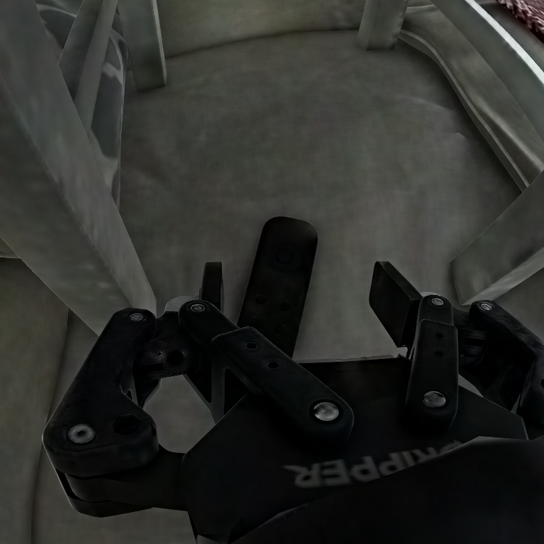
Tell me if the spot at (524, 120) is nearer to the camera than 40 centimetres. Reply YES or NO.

YES

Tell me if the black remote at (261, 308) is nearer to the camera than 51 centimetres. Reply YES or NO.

YES

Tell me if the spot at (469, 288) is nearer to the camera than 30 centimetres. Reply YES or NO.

YES

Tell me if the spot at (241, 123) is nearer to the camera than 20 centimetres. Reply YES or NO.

NO

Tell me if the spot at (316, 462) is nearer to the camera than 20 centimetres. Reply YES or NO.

YES

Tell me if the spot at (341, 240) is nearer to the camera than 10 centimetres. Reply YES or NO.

NO

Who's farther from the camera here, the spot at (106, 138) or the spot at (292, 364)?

The spot at (106, 138)

